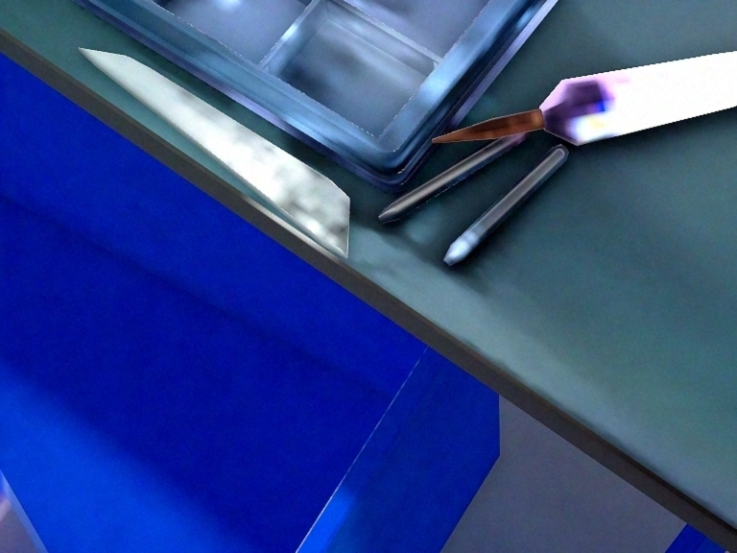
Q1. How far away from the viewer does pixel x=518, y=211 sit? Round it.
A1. 1.3 meters

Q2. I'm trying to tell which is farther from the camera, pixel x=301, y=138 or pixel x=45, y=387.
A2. Pixel x=45, y=387

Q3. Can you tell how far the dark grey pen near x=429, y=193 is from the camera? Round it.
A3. 1.3 meters

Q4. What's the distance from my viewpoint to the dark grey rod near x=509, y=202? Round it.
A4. 1.2 meters

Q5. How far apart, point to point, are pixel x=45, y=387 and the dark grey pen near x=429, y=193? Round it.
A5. 0.9 meters

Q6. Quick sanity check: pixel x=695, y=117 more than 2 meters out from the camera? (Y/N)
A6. N

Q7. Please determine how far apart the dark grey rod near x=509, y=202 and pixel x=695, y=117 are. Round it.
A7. 0.1 meters

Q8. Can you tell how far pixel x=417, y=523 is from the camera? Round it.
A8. 1.9 meters

